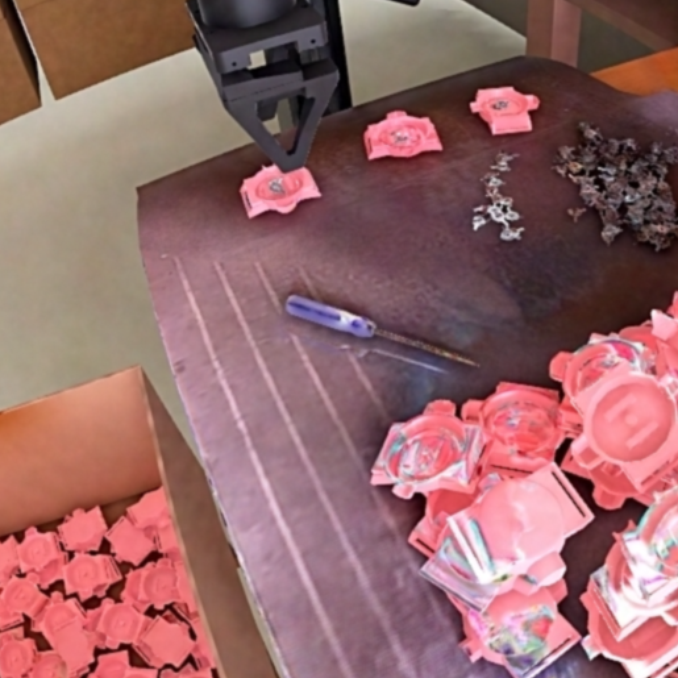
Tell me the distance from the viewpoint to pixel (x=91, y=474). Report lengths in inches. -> 28.3 inches.
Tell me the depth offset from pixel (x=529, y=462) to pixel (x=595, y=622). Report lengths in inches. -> -1.9 inches.
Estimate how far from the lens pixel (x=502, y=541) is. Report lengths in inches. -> 10.8 inches.
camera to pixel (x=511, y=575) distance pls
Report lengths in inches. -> 10.9 inches.
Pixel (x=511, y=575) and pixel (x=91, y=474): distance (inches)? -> 22.6 inches.
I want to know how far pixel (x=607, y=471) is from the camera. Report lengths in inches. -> 11.5 inches.
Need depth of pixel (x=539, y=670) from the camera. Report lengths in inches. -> 10.1 inches.
